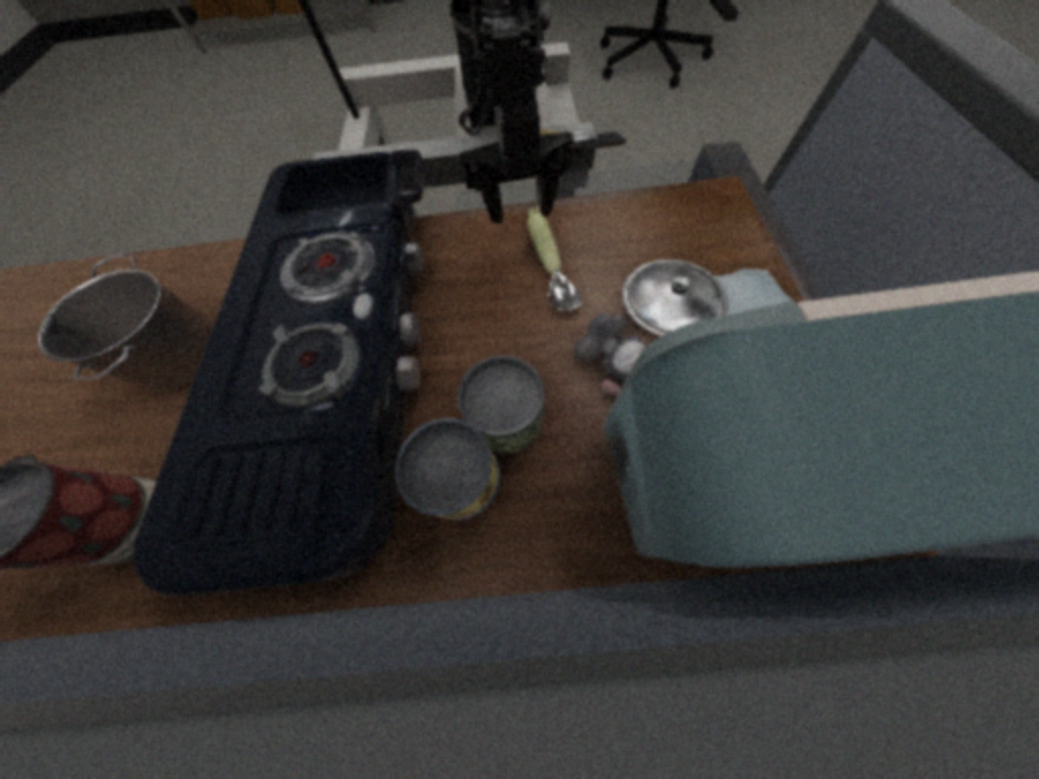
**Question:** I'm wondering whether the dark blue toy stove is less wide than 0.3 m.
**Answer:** yes

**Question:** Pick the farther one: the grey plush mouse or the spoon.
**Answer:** spoon

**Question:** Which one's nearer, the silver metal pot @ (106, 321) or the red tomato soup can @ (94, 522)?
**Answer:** red tomato soup can

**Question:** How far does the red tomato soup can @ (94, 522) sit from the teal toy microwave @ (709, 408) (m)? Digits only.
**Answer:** 0.376

